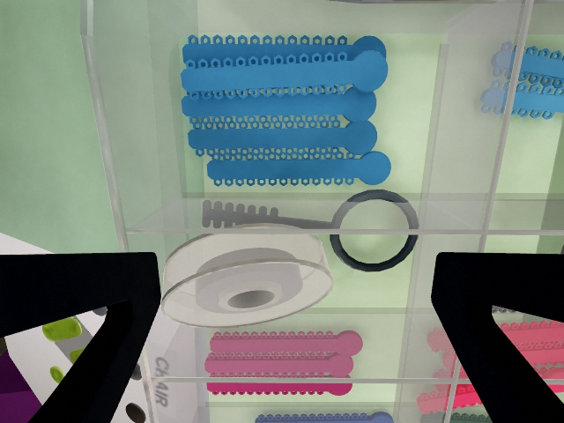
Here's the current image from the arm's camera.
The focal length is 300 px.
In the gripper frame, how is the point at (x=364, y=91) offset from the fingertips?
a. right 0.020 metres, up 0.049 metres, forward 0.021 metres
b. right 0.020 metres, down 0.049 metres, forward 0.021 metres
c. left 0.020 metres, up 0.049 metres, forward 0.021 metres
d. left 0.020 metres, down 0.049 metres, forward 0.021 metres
a
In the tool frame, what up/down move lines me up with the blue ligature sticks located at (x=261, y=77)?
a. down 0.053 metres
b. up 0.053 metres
b
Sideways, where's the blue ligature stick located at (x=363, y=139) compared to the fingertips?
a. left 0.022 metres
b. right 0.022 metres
b
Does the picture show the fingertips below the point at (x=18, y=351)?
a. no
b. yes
a
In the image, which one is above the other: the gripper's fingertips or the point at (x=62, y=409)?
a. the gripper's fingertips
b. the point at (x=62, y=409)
a
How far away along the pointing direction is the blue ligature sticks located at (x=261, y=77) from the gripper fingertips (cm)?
2.1 centimetres.
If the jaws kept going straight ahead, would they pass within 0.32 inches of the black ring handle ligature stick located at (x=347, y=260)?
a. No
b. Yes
a
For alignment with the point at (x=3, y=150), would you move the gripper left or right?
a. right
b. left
b
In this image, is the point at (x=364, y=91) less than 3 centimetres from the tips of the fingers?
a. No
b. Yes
a
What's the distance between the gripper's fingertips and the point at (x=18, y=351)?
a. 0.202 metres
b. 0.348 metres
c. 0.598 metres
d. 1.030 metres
a
